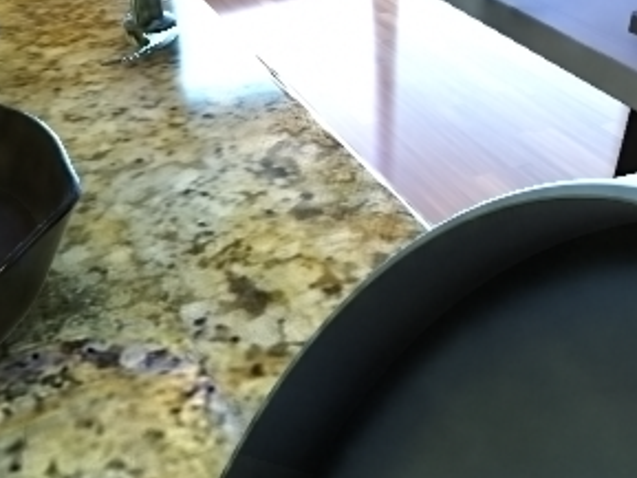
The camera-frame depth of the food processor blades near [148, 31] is 0.389 metres.
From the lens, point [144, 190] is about 0.281 metres away.
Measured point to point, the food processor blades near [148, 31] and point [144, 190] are 0.141 metres apart.
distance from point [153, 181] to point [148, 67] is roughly 0.112 metres
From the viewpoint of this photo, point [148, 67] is 0.376 metres away.
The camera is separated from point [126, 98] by 0.348 metres.
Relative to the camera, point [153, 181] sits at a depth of 0.286 metres.
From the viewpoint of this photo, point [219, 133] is 0.315 metres away.
